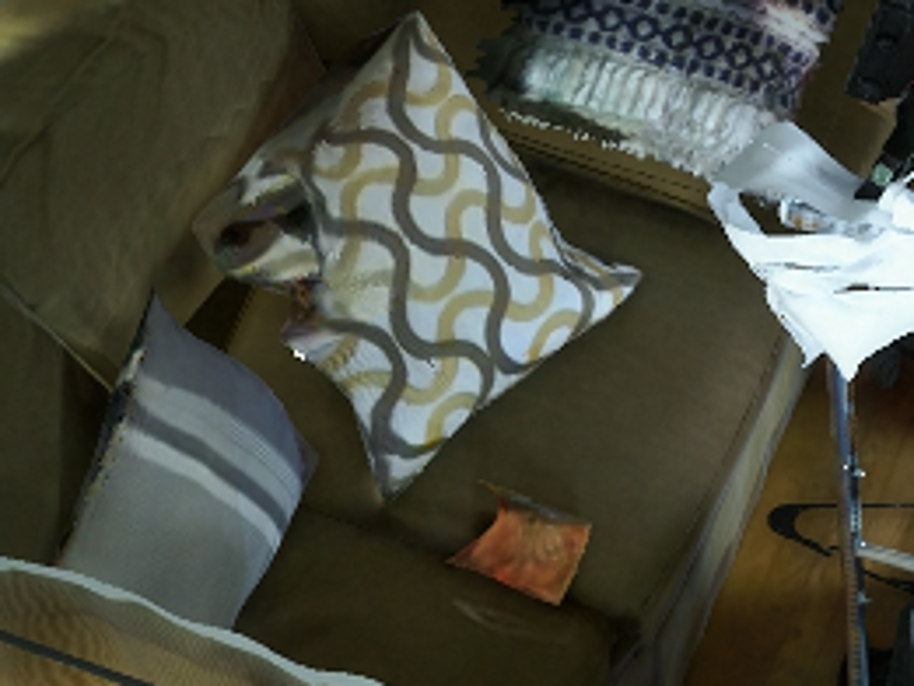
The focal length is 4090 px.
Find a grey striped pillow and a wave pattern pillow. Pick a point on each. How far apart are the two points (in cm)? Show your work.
Grey striped pillow: at (201, 460), depth ≈ 490.9 cm
Wave pattern pillow: at (386, 211), depth ≈ 502.4 cm
Difference across the image ≈ 36.3 cm
Depth difference = 502.4 − 490.9 = 11.5 cm
Distance = √(difference across the image² + depth difference²) = √(36.3² + 11.5²) = 38.1 cm
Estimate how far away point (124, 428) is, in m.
4.863
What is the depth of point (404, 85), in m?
5.090
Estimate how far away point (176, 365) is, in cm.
491.4
